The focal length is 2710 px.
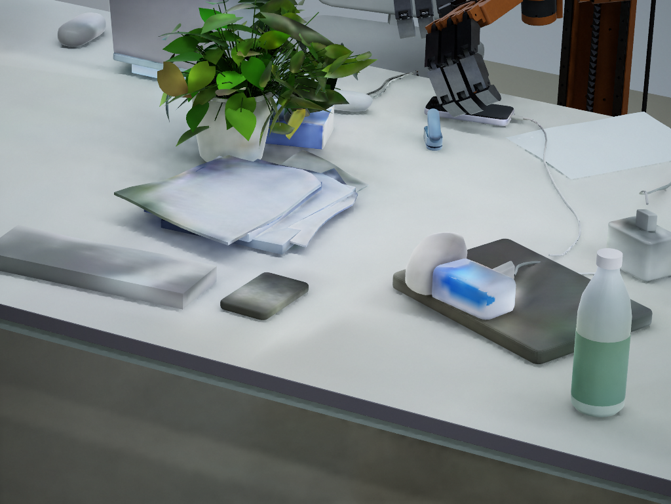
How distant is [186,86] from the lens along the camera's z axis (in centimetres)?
449.0

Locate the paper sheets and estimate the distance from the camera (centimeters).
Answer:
[244,191], 443.1 centimeters

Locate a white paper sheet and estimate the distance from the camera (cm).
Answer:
(592, 156), 472.0 cm

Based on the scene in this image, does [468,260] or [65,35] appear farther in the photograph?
[65,35]

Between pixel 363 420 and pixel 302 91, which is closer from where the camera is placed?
pixel 363 420

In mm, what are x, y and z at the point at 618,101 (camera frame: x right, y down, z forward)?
(574, -305, 5486)

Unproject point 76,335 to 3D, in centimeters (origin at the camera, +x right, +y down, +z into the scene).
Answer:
(-38.8, 12.4, 405.1)

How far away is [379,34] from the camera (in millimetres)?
6121

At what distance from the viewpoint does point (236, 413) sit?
213.07 inches

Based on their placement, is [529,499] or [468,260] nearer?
[468,260]

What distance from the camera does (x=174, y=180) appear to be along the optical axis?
4.457 m

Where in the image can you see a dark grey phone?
(265, 302)

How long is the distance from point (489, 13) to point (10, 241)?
1032 mm

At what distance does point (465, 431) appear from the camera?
3.791 metres

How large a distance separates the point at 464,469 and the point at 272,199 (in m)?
1.031

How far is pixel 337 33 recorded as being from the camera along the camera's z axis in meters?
6.115

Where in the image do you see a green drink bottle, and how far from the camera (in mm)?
(607, 379), 3795 mm

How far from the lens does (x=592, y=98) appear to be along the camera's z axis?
5.523 m

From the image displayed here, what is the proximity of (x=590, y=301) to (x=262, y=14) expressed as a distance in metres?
1.070

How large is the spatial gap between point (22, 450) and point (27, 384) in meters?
0.281

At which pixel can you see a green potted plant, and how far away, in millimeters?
(242,117), 4486 millimeters

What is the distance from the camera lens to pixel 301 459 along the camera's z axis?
524.7cm
